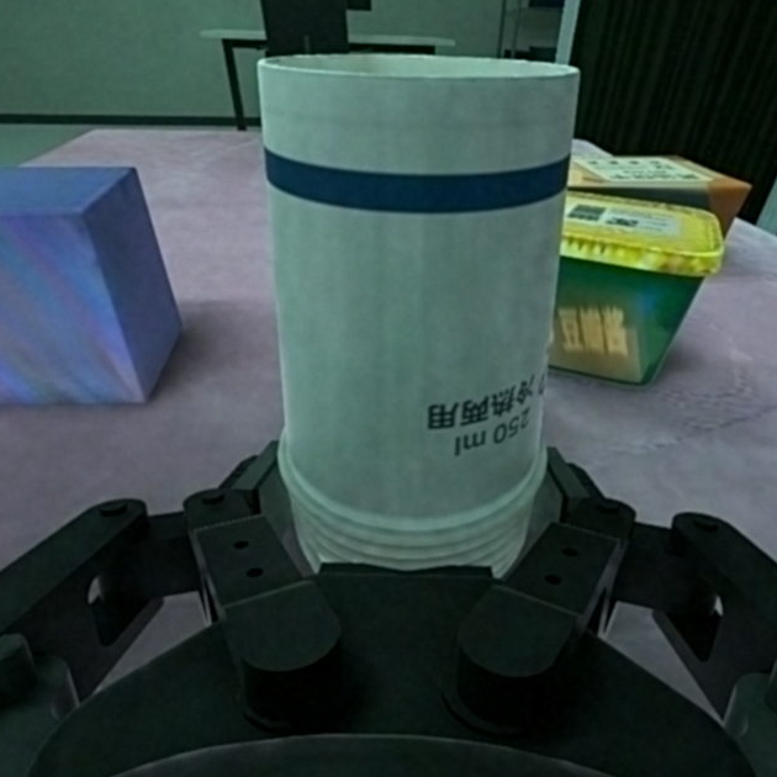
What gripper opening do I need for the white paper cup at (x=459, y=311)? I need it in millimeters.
About 54 mm.
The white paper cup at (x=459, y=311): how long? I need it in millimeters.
About 106 mm.
